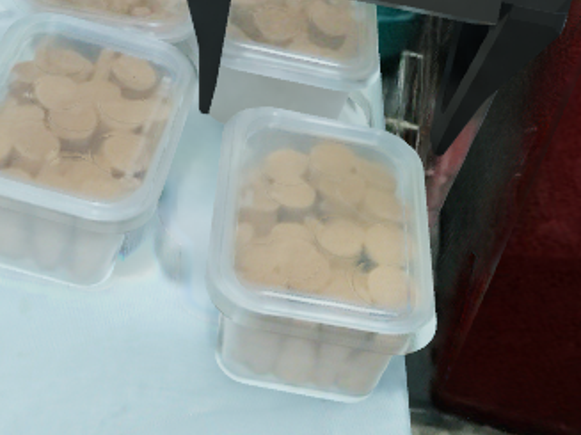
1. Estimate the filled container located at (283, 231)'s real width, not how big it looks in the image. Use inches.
3.1 inches
